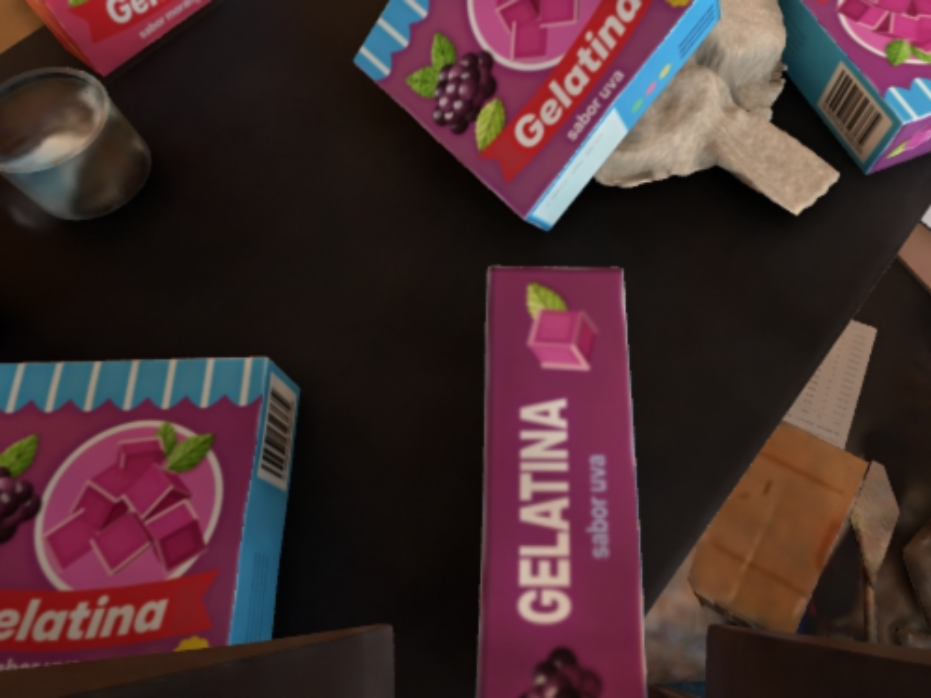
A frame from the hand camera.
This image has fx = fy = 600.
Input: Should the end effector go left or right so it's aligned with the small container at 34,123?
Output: Left.
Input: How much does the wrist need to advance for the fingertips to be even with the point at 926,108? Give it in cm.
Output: Approx. 12.5 cm.
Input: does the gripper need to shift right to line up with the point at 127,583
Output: No.
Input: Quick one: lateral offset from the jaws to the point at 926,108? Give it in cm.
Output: 13.4 cm right.
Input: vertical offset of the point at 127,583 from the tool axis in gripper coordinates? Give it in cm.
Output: 1.0 cm down.
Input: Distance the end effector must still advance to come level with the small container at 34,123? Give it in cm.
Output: Approx. 12.5 cm.
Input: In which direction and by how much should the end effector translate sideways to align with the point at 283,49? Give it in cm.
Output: 10.9 cm left.
